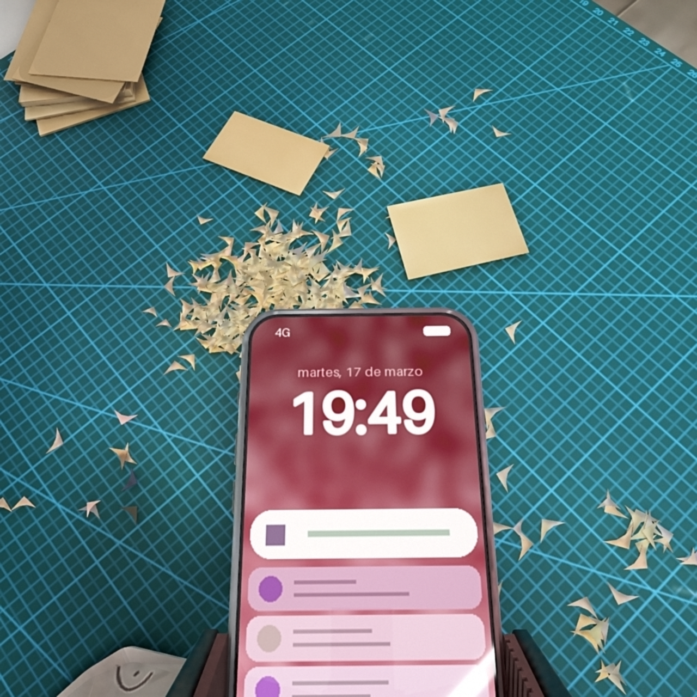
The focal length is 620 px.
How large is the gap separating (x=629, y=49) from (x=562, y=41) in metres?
0.034

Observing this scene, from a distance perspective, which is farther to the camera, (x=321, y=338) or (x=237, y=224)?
(x=237, y=224)

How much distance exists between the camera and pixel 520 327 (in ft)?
0.885

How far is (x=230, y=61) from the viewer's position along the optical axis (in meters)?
0.334

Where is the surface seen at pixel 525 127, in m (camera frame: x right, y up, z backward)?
(0.088, 0.110, -0.307)

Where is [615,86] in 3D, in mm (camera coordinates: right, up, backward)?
(135, 132, -312)

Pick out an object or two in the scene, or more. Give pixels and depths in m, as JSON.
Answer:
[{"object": "phone", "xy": [315, 519], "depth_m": 0.176}, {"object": "small tan card", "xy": [483, 239], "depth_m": 0.283}]

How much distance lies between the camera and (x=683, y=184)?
290 mm

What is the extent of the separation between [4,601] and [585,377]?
0.251 meters

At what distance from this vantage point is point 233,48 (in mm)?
337

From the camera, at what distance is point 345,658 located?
16.4 cm

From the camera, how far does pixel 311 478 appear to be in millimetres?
179

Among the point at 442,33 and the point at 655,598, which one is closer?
the point at 655,598

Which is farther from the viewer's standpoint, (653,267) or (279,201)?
(279,201)

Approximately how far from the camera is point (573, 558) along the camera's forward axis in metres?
0.235

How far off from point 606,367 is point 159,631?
208mm

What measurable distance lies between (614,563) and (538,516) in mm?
32

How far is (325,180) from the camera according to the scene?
0.303 meters
